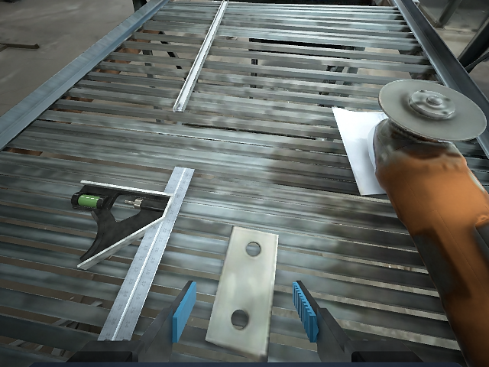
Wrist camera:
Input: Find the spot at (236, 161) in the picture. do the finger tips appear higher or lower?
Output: Lower
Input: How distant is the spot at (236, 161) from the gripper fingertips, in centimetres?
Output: 15.3 cm
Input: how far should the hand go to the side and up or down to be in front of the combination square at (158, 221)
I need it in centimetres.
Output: 8.8 cm left, 5.3 cm up
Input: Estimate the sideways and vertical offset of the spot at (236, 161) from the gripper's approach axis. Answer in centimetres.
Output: 1.1 cm left, 12.1 cm up
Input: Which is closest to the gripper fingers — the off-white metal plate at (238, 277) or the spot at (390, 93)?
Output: The off-white metal plate at (238, 277)
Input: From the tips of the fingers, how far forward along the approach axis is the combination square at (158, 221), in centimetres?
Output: 3.6 cm
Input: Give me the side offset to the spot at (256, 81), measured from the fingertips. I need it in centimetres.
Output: 2.2 cm right
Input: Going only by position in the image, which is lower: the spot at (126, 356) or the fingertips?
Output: The spot at (126, 356)
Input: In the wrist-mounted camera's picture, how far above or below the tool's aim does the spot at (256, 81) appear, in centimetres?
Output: 28.3 cm up
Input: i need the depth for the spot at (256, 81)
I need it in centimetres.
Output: 37.9 cm
